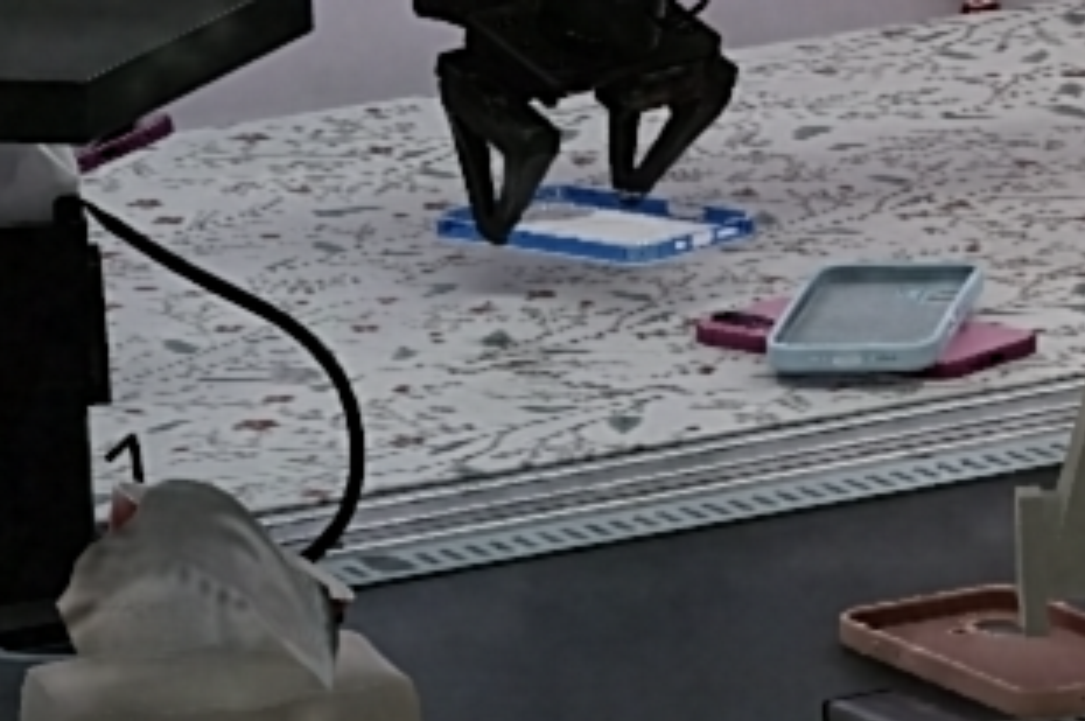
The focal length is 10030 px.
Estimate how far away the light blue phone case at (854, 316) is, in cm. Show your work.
Physical size ≈ 8.1 cm
Edges: (780, 316), (966, 316)
Size in pixels = 966 - 780 = 186 px
Depth = focal length · physical size / size in pixels = 10030 · 8.1 / 186 = 436.8 cm
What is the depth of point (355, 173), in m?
4.781
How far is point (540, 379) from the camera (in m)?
4.360
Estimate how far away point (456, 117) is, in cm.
447.8
